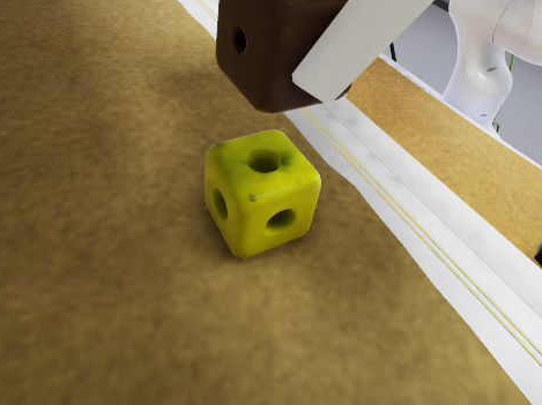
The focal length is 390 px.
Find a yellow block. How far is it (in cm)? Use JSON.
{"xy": [279, 178], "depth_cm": 15.0}
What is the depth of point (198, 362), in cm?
13.1
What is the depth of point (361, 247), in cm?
17.4
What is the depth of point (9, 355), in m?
0.13
